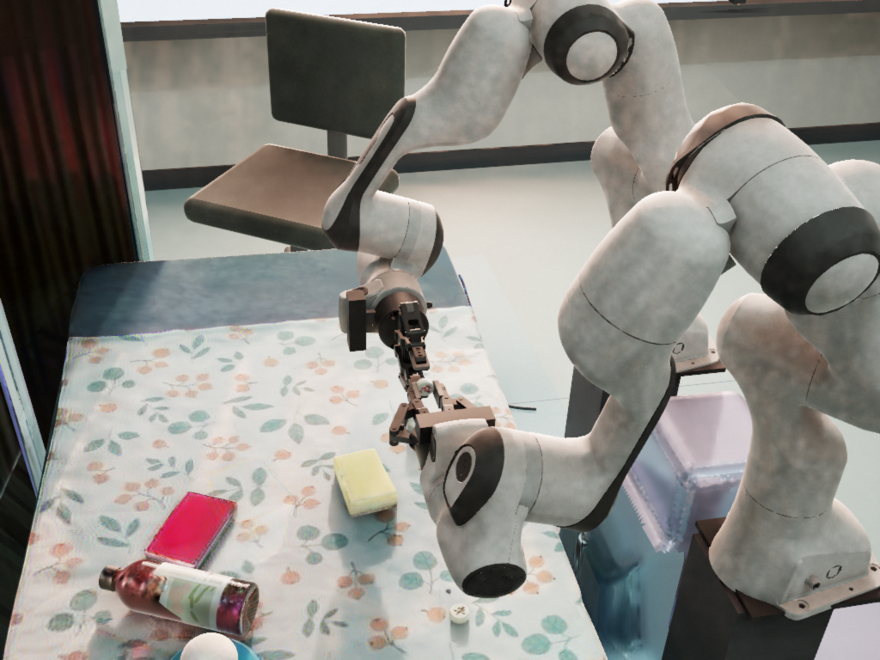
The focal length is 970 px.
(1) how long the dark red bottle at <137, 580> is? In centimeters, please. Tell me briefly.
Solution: Looks like 18 cm.
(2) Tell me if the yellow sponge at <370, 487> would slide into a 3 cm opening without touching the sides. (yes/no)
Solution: No
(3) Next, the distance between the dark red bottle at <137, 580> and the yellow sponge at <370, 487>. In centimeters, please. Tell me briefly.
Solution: Estimated: 34 cm.
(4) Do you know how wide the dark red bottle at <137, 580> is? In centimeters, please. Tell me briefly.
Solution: The dark red bottle at <137, 580>: about 6 cm.
